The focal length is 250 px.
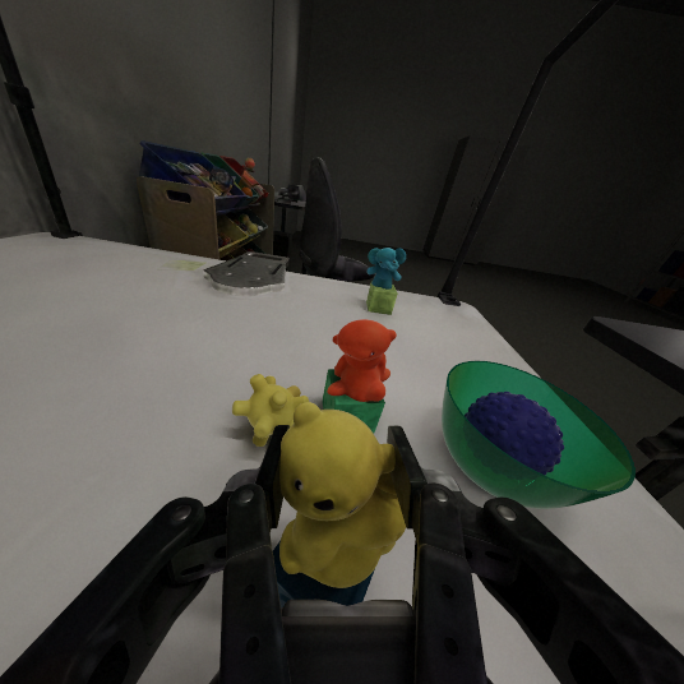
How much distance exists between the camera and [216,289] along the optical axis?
535mm

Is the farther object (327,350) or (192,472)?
(327,350)

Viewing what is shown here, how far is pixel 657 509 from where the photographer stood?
295mm

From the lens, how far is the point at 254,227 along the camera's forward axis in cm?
144.4

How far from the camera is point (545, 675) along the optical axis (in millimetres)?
178

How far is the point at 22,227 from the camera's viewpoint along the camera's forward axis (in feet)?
1.983

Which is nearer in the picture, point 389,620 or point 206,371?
point 389,620

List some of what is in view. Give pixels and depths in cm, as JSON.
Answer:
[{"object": "orange toy", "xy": [368, 355], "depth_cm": 24.0}, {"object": "light green cube", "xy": [383, 296], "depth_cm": 55.7}, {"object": "chair", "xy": [317, 226], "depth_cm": 148.1}, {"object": "yellow animal toy", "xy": [340, 553], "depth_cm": 12.3}, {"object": "blue elephant toy", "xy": [382, 269], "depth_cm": 54.2}]

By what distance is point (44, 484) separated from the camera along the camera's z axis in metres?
0.200

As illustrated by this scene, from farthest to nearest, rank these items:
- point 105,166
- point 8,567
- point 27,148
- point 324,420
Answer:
point 105,166 > point 27,148 > point 8,567 > point 324,420

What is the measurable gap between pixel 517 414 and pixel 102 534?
0.353 m

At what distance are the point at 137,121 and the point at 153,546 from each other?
158.4 cm

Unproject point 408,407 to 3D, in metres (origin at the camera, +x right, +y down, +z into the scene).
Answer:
(0.085, 0.084, 0.350)

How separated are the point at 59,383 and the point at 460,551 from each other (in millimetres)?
411

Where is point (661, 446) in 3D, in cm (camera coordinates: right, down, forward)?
(36.0, 11.4, 31.7)

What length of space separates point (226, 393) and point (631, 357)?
564mm

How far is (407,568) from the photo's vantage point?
0.207m

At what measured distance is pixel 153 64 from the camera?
1007 millimetres
